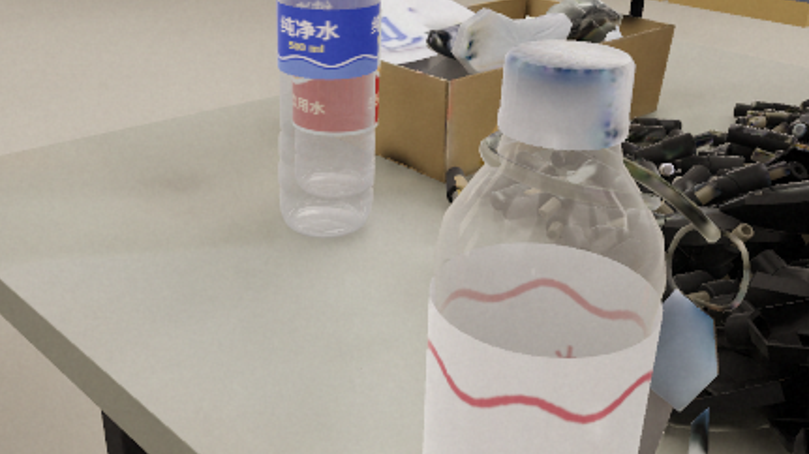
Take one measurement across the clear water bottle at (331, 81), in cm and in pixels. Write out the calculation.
Real span ≈ 6.2 cm
Opposite edges: (279, 81), (375, 81)
Apparent span = 375 - 279 = 96 px
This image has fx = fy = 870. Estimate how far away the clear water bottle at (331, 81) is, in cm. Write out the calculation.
Depth = focal length · real span / apparent span = 870 · 6.2 / 96 = 56.2 cm
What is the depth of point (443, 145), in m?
0.687
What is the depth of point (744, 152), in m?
0.643
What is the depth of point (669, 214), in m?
0.526
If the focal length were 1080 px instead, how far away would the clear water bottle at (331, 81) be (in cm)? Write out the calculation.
Depth = focal length · real span / apparent span = 1080 · 6.2 / 96 = 69.8 cm
